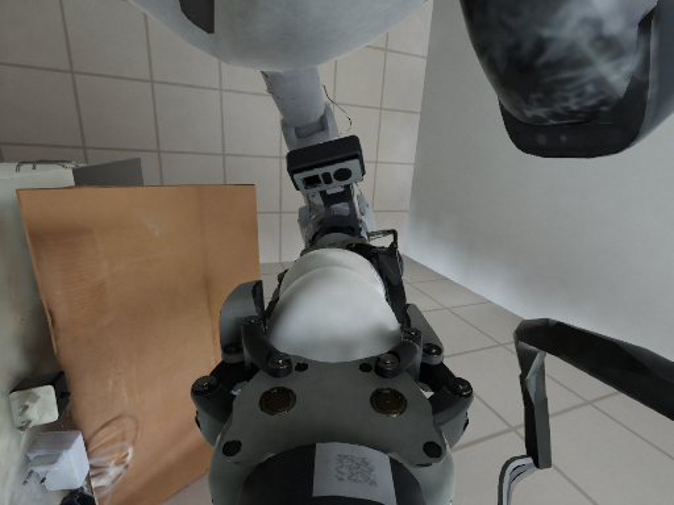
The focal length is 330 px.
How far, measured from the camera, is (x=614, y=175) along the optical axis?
117.0cm

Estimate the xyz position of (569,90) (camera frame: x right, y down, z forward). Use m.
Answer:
(0.203, -0.142, 0.285)

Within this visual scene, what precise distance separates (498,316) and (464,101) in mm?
1176

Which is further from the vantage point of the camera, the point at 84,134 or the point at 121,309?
the point at 84,134

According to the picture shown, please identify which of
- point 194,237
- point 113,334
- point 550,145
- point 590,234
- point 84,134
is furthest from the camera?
point 84,134

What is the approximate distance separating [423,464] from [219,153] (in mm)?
1944

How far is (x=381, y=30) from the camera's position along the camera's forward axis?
0.231 metres

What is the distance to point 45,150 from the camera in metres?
1.536

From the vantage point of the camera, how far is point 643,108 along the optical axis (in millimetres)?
269

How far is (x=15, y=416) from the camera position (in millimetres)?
408

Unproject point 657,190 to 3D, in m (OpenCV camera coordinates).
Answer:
(1.043, -0.203, 1.060)

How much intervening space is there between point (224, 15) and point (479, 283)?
6.011 feet

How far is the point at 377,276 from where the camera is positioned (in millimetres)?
237

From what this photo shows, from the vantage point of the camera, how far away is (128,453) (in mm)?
551

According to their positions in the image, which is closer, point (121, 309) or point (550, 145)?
point (550, 145)

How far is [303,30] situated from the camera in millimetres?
192

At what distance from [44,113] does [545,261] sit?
2.360 meters
